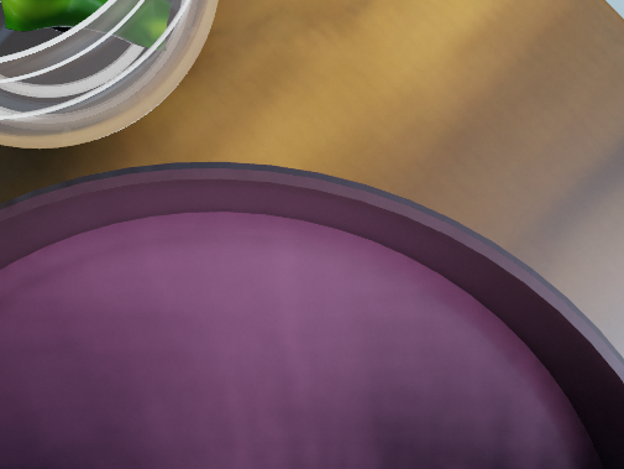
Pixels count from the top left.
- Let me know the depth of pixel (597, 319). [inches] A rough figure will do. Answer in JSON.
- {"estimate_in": 11}
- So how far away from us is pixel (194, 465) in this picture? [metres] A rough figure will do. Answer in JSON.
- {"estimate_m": 0.10}
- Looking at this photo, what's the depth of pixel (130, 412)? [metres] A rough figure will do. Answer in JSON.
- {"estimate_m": 0.10}
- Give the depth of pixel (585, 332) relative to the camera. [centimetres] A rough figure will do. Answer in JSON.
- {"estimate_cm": 9}
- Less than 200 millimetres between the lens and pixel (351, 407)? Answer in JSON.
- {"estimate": true}
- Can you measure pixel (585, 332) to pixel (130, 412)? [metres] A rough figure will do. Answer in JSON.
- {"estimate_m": 0.04}
